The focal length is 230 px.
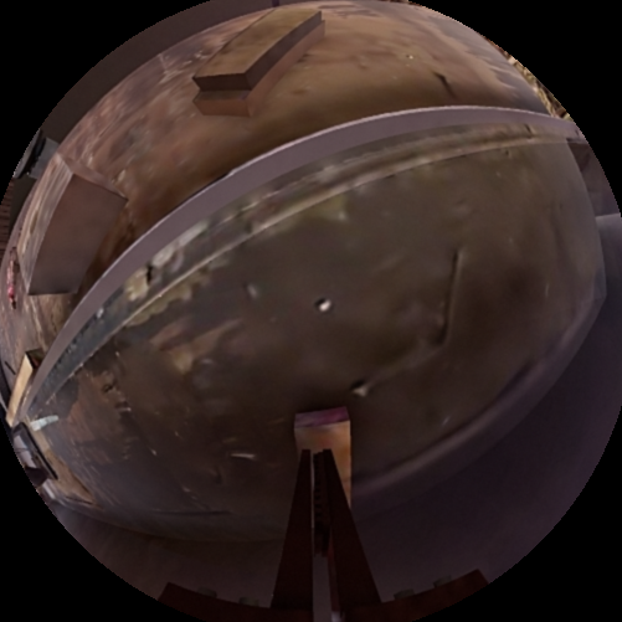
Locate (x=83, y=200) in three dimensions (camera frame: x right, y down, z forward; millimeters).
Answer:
(-173, -85, 92)

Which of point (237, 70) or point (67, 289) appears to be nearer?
point (237, 70)

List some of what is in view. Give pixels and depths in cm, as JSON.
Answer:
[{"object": "brown wooden block", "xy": [82, 210], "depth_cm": 9.7}, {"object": "long metal rail", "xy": [262, 185], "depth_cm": 13.8}, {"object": "wood offcut", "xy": [222, 73], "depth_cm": 8.8}]

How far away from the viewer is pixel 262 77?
0.11 meters

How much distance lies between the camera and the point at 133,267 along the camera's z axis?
13.6cm

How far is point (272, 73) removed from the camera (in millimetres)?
112

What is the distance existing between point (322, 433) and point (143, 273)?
18.4 centimetres

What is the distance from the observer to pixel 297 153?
0.388 ft

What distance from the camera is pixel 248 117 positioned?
132 millimetres

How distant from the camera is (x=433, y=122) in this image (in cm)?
12.0

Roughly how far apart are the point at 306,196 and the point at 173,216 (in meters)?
0.09

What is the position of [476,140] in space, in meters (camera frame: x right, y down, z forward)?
(0.159, -0.164, 0.130)

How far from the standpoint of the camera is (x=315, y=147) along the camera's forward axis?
0.390ft

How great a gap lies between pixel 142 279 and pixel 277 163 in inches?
5.37

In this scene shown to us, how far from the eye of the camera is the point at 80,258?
126 mm

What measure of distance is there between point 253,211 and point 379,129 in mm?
109
